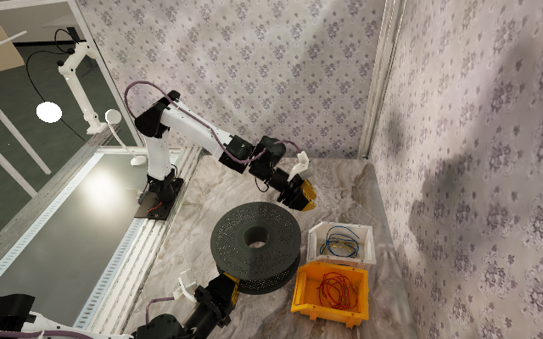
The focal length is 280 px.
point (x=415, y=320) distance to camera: 67.7 centimeters
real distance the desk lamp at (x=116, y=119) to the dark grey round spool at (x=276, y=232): 83.6 centimeters
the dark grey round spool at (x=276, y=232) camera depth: 61.6 centimeters
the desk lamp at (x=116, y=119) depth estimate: 107.7 centimeters
